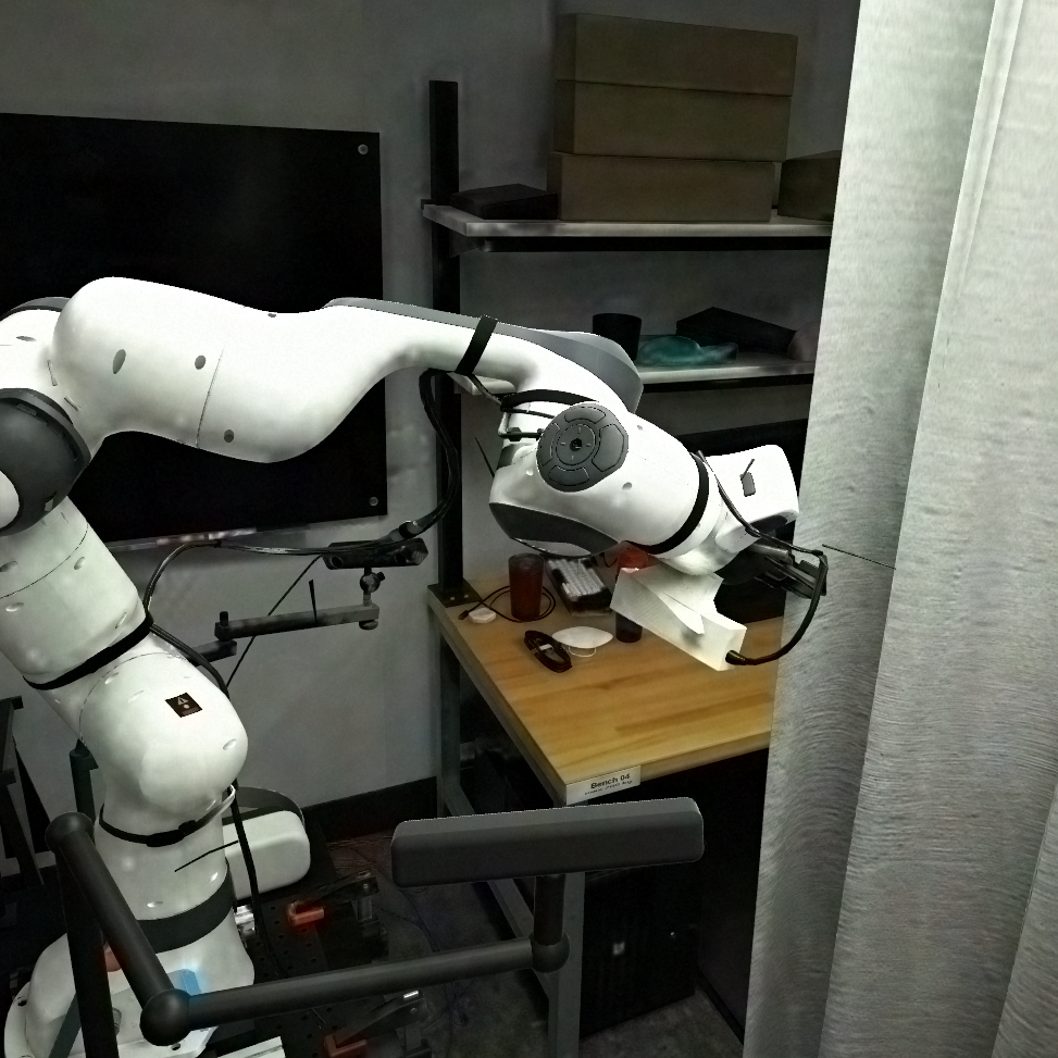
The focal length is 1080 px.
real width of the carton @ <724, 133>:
0.14 meters
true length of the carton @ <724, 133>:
0.55 meters
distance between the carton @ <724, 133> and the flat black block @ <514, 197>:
0.50 meters
